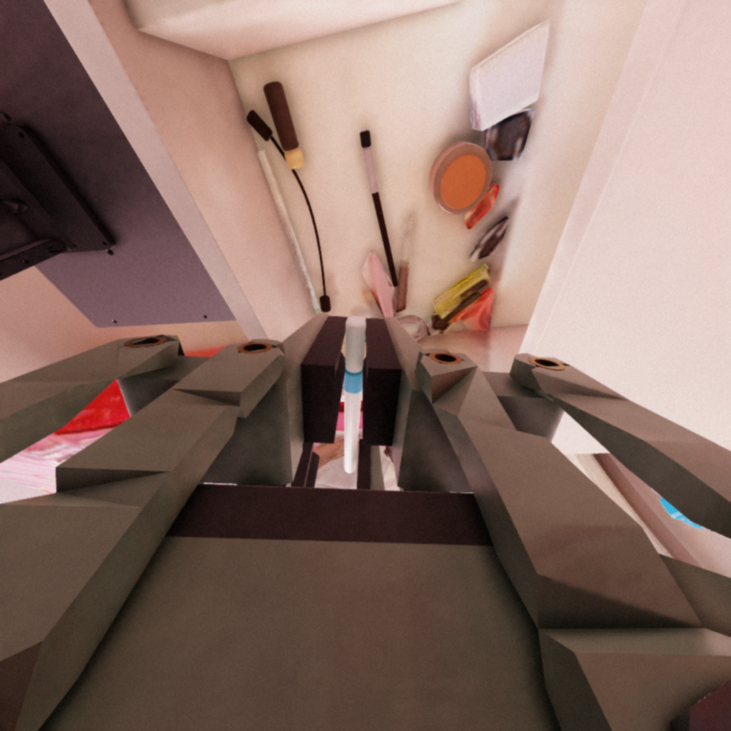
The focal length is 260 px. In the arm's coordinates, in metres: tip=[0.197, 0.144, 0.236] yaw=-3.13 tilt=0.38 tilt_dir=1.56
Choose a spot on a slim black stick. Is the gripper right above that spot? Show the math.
Slim black stick: pixel (370, 162)
Spot straight below the gripper: (366, 213)
Gap right in the picture: about 0.001 m
Gap up in the picture: about 0.038 m
Picture right, in the arm's axes = (cos(yaw), sin(yaw)) = (cos(-3.13), sin(-3.13)) = (-1.000, -0.012)
Picture up, in the arm's axes = (-sin(yaw), cos(yaw)) = (0.012, -1.000)
Move = gap right * picture right + gap up * picture up = 0.001 * (-1.000, -0.012) + 0.038 * (0.012, -1.000) = (-0.001, -0.038) m
Target = tip + move = (0.197, 0.144) + (-0.001, -0.038) = (0.196, 0.106) m
Distance to move = sqrt((-0.001)^2 + (-0.038)^2) = 0.038 m
Lined up (within 0.02 m)? 0.038 >= 0.02, so no
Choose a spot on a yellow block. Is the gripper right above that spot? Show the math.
Yellow block: pixel (452, 295)
Spot straight below the gripper: (366, 213)
Gap right in the picture: about 0.098 m
Gap up in the picture: about -0.069 m
Picture right, in the arm's axes = (cos(yaw), sin(yaw)) = (cos(-3.13), sin(-3.13)) = (-1.000, -0.012)
Picture up, in the arm's axes = (-sin(yaw), cos(yaw)) = (0.012, -1.000)
Move = gap right * picture right + gap up * picture up = 0.098 * (-1.000, -0.012) + (-0.069) * (0.012, -1.000) = (-0.099, 0.068) m
Target = tip + move = (0.197, 0.144) + (-0.099, 0.068) = (0.098, 0.212) m
Distance to move = sqrt((-0.099)^2 + 0.068^2) = 0.120 m
Lined up (within 0.02 m)? 0.120 >= 0.02, so no
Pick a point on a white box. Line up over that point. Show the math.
White box: pixel (521, 59)
Spot straight below the gripper: (366, 213)
Gap right in the picture: about 0.087 m
Gap up in the picture: about 0.093 m
Picture right, in the arm's axes = (cos(yaw), sin(yaw)) = (cos(-3.13), sin(-3.13)) = (-1.000, -0.012)
Picture up, in the arm's axes = (-sin(yaw), cos(yaw)) = (0.012, -1.000)
Move = gap right * picture right + gap up * picture up = 0.087 * (-1.000, -0.012) + 0.093 * (0.012, -1.000) = (-0.086, -0.094) m
Target = tip + move = (0.197, 0.144) + (-0.086, -0.094) = (0.111, 0.050) m
Distance to move = sqrt((-0.086)^2 + (-0.094)^2) = 0.127 m
Lined up to begin with (within 0.02 m)? 0.127 >= 0.02, so no
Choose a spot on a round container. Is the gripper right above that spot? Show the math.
Round container: pixel (475, 149)
Spot straight below the gripper: (366, 213)
Gap right in the picture: about 0.074 m
Gap up in the picture: about 0.052 m
Picture right, in the arm's axes = (cos(yaw), sin(yaw)) = (cos(-3.13), sin(-3.13)) = (-1.000, -0.012)
Picture up, in the arm's axes = (-sin(yaw), cos(yaw)) = (0.012, -1.000)
Move = gap right * picture right + gap up * picture up = 0.074 * (-1.000, -0.012) + 0.052 * (0.012, -1.000) = (-0.073, -0.053) m
Target = tip + move = (0.197, 0.144) + (-0.073, -0.053) = (0.124, 0.091) m
Distance to move = sqrt((-0.073)^2 + (-0.053)^2) = 0.090 m
Lined up (within 0.02 m)? 0.090 >= 0.02, so no
